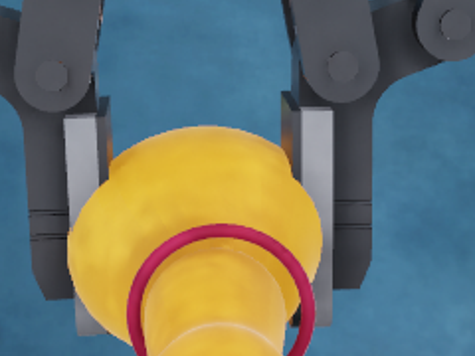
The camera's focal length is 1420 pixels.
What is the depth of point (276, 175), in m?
0.226
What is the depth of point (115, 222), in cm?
21.8
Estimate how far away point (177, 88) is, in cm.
53.1
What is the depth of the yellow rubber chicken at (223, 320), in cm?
22.4
